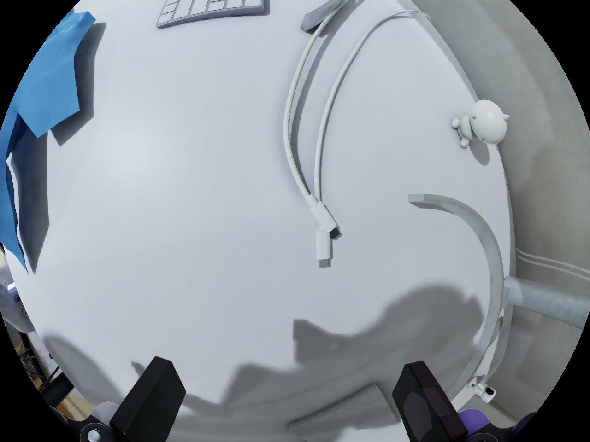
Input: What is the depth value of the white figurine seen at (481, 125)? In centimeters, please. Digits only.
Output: 14.1
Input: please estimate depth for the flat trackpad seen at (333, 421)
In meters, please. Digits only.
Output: 0.167
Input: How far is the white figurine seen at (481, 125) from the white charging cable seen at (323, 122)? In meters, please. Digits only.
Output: 0.170
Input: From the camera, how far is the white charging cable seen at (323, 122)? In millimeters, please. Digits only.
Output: 151
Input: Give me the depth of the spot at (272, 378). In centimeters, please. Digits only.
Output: 16.1
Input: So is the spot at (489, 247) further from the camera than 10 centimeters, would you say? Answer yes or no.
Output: Yes
